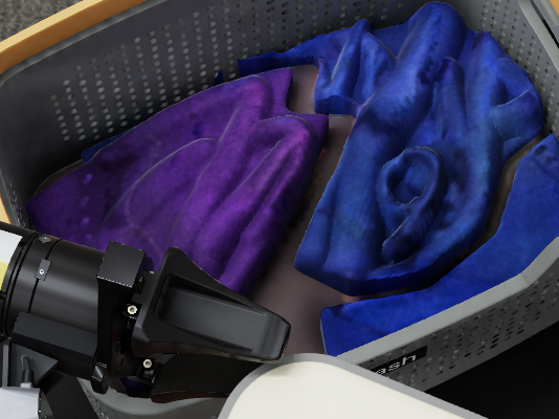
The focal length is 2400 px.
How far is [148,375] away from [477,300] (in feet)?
0.75

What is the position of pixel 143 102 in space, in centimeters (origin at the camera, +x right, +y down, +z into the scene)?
(-9.0, -7.1, 159.5)

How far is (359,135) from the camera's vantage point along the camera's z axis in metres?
1.53

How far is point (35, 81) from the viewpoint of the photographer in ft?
4.91

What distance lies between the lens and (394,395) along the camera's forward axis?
1.20 meters

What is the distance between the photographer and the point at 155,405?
136.6 cm

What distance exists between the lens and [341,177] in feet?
4.98

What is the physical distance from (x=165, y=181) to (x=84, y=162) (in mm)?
93

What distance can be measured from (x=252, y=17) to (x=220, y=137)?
0.08 m

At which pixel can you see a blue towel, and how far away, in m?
[445, 124], 1.549 m

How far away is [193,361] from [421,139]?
345 mm

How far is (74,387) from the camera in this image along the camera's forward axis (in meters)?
1.58

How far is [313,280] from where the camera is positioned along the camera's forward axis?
1541mm

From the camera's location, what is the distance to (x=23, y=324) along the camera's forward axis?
122.0 centimetres

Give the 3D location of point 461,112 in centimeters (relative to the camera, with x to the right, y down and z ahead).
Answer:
(11.7, -6.3, 154.7)
